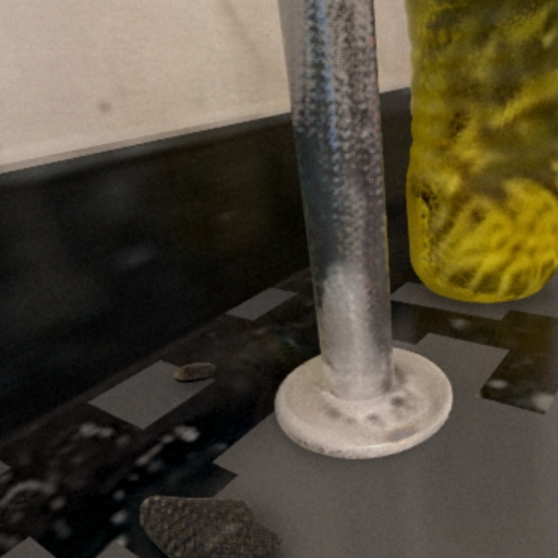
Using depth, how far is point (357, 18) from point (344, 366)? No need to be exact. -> approx. 3 inches
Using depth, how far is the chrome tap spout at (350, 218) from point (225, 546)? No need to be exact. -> approx. 3 inches
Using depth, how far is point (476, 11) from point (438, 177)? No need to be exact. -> approx. 2 inches
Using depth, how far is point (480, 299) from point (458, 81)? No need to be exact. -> approx. 3 inches
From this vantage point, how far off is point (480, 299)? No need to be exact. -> approx. 8 inches
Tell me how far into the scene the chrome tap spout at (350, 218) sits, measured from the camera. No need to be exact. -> approx. 5 inches
